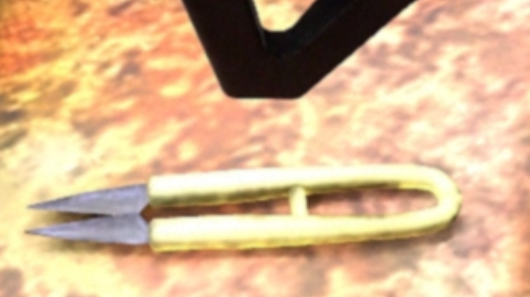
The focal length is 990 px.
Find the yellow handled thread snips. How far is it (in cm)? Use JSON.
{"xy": [324, 178], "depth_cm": 25.0}
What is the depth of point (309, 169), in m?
0.251
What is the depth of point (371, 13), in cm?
15.6
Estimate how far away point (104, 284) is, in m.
0.235
